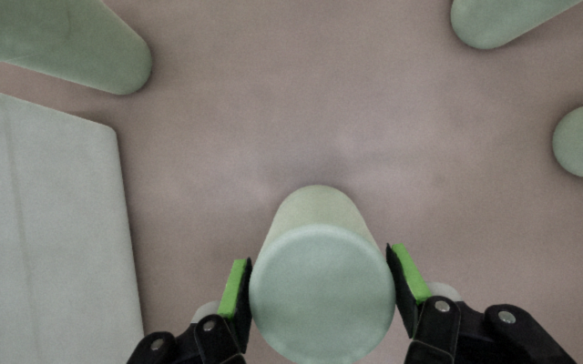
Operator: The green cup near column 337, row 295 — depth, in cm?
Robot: The depth of the green cup near column 337, row 295 is 12.7 cm.
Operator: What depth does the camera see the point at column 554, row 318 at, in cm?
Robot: The distance between the lens and the point at column 554, row 318 is 27.2 cm.
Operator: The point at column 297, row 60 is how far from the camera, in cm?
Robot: The z-distance from the camera to the point at column 297, row 60 is 28.3 cm.
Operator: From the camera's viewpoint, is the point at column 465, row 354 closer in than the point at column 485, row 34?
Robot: yes
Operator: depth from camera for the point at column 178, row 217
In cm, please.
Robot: The point at column 178, row 217 has a depth from the camera of 29.9 cm.
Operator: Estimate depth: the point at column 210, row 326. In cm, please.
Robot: Along the camera's viewing axis, the point at column 210, row 326 is 10.8 cm out.
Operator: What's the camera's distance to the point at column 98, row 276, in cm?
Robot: The picture puts the point at column 98, row 276 at a depth of 24.8 cm.
